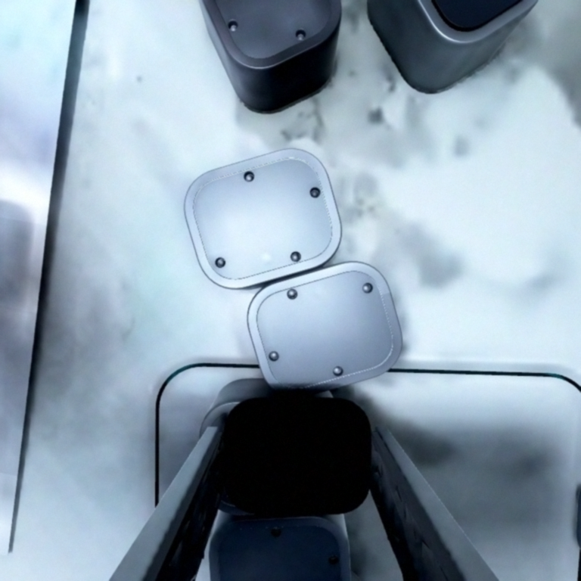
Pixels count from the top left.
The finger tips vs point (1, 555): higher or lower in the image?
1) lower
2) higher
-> 2
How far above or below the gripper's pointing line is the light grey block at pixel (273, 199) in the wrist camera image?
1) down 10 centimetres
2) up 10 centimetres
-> 2
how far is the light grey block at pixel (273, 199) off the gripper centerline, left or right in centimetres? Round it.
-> left 1 centimetre
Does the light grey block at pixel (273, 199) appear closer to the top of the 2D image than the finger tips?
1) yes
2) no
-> 1
